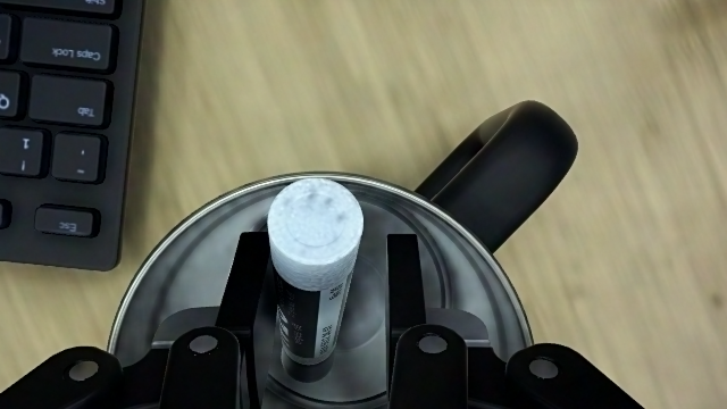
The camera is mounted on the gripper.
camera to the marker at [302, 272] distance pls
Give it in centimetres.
Maybe 13.0 cm.

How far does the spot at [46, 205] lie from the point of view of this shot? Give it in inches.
9.0 in or so.

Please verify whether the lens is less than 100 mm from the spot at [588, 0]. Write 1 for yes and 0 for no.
0

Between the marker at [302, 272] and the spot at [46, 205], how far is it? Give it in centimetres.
Somewhere around 13.8 cm.

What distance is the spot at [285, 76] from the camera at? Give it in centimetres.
It's 24.9 cm away.

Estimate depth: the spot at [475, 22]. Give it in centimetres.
I'd say 24.8 cm.

